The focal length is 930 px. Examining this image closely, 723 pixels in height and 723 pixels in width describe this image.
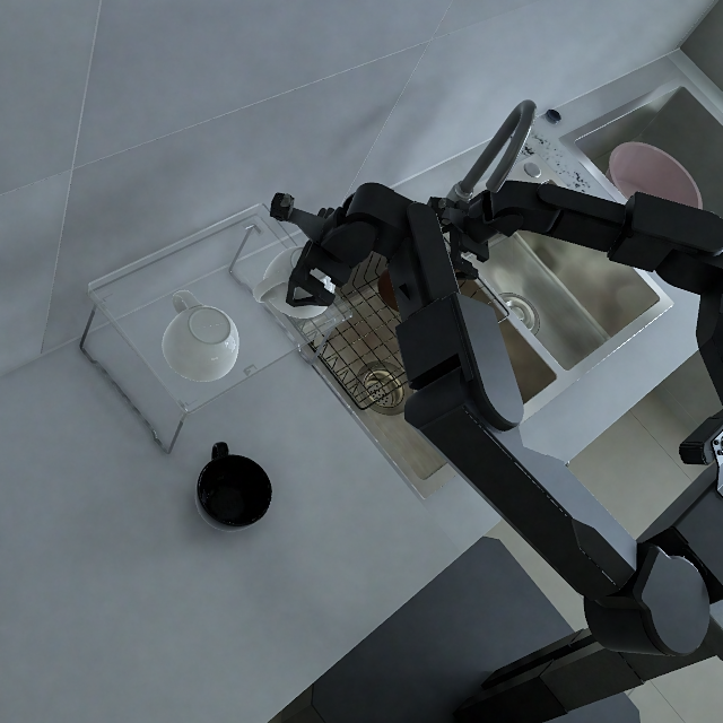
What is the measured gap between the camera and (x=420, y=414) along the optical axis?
1.058 m

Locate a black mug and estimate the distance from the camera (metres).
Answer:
(232, 503), 1.333 metres

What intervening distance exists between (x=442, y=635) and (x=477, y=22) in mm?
1254

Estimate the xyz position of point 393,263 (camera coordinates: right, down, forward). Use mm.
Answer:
(41, -123, 1178)

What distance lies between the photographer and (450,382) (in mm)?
1043

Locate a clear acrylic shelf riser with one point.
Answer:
(244, 254)

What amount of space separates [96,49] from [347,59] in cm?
43.7

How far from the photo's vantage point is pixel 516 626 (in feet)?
6.854

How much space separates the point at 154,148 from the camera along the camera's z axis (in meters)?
1.099

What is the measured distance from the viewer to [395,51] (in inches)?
51.98

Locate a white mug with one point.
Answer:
[216,343]

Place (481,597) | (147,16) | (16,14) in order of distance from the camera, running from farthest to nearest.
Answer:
(481,597), (147,16), (16,14)

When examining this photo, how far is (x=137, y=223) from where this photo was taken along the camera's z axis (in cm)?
122.0

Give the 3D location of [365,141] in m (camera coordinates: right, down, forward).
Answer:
(0.006, -0.356, 1.514)

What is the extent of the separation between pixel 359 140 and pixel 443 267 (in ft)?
1.458

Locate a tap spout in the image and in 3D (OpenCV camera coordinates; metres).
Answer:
[525,109], at (0.256, -0.393, 1.456)

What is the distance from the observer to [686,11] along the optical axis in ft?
7.136

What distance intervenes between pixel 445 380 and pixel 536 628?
48.64 inches

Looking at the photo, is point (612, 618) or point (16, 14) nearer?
point (16, 14)

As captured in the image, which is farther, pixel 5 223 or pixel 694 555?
pixel 694 555

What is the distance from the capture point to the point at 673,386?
2897 mm
